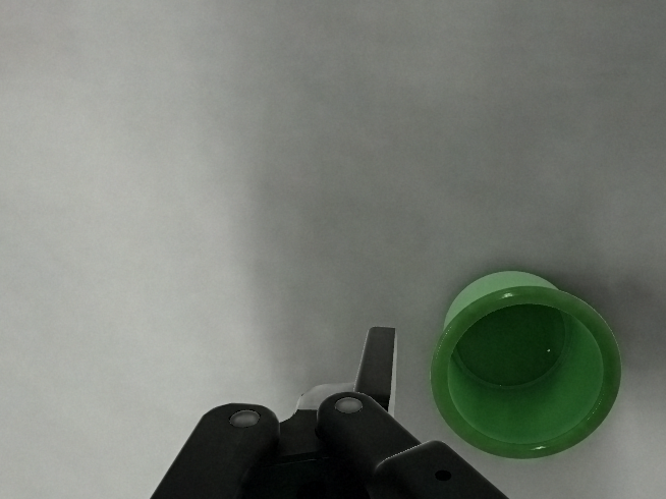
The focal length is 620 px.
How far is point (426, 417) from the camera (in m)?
0.227
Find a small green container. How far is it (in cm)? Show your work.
Position in the image: (554, 398)
Endpoints: (443, 330), (608, 413)
Apparent size = sqrt((608 - 443)^2 + (413 - 330)^2) = 185 px
Real size: about 5.5 cm
Depth = focal length * real size / apparent size = 620 * 5.5 / 185 = 18.4 cm
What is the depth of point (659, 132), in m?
0.196
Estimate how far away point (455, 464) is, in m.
0.091
